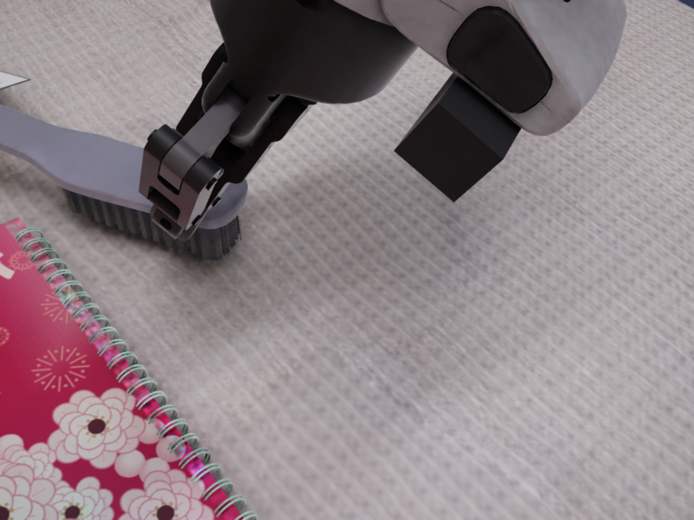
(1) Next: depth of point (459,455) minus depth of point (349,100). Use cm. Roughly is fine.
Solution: Roughly 7 cm farther from the camera.
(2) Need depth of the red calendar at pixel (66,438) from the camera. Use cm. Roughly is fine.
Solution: Its depth is about 31 cm.
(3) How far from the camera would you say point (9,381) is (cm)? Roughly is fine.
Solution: Point (9,381) sits about 32 cm away.
